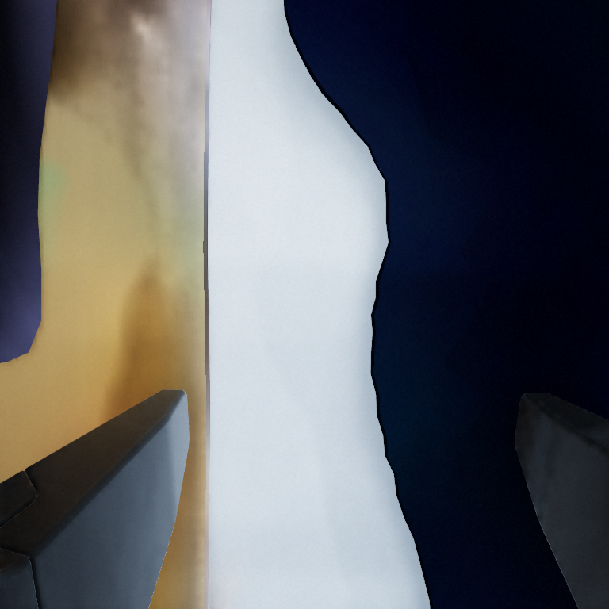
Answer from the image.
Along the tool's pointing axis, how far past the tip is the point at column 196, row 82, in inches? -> 1.3 in
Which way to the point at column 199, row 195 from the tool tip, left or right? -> left
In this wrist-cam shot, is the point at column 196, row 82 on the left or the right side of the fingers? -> left
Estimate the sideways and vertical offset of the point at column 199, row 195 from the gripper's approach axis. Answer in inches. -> left by 1.1 in; up by 1.3 in
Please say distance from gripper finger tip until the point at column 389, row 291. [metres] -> 0.026 m
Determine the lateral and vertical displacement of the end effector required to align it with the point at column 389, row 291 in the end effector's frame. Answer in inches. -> right by 0.3 in; up by 0.7 in
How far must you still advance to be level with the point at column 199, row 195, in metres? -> 0.030 m
